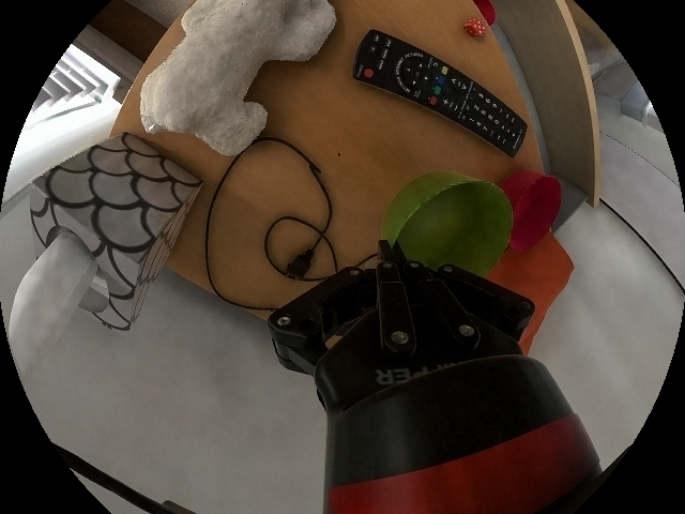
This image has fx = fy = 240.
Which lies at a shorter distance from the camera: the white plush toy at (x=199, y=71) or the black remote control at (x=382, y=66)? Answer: The white plush toy.
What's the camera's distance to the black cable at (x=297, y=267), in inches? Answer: 10.7 inches.
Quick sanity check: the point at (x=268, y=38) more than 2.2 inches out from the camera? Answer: Yep.
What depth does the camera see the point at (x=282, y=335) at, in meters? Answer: 0.086 meters.
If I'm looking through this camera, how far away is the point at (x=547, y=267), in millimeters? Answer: 279 millimeters.
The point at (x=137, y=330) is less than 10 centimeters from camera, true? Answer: Nope.
